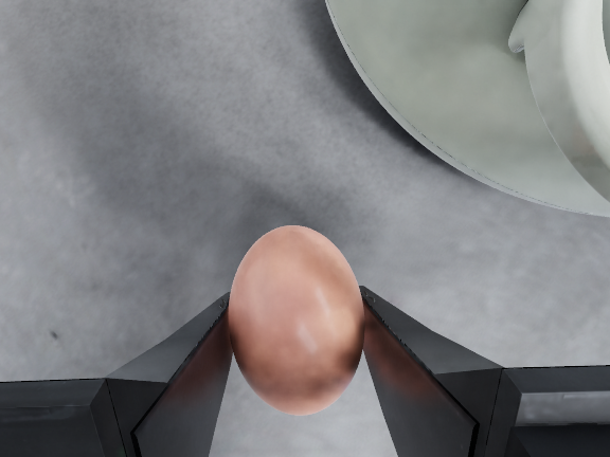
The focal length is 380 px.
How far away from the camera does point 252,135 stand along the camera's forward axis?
18.0 cm

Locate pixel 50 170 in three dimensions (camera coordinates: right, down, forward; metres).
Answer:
(-0.121, -0.027, 0.173)

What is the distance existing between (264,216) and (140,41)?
10.5 centimetres

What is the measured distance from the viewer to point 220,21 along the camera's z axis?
0.601 feet

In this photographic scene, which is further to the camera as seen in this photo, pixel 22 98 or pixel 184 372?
pixel 22 98

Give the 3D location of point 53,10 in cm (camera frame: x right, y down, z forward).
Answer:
(-12.4, -10.8, 17.9)

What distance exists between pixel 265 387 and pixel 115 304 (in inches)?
3.95

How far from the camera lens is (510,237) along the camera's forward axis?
182mm

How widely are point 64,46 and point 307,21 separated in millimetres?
119

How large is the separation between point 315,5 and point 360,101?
0.053 m

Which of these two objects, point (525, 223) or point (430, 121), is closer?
point (430, 121)

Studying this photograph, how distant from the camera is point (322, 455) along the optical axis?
170mm

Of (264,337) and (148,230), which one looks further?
(148,230)

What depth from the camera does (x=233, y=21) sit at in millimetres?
184

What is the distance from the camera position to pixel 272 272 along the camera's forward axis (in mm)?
103

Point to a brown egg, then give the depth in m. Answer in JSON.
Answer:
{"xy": [318, 355], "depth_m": 0.100}

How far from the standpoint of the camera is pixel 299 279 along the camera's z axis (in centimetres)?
10.1

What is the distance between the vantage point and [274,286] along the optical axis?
0.332ft
